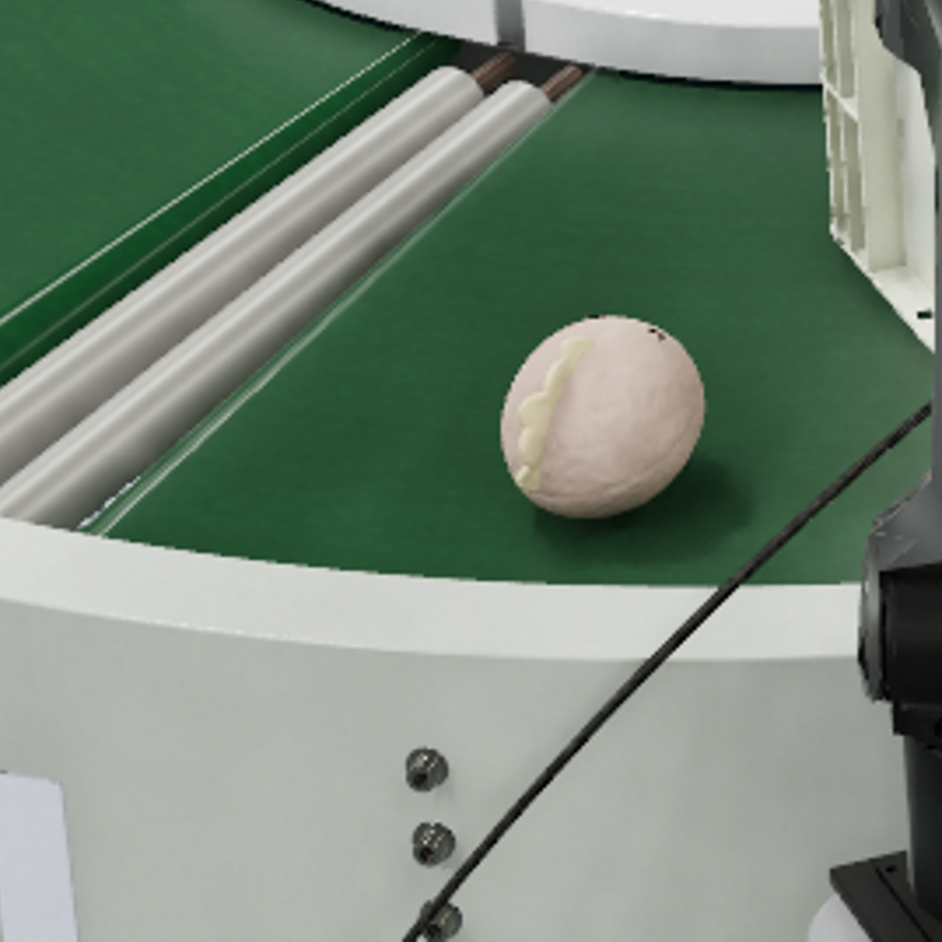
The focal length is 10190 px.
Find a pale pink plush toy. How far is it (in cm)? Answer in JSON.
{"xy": [590, 414], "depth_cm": 437.3}
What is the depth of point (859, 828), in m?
4.259
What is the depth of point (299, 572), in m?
4.319
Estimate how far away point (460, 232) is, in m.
4.664
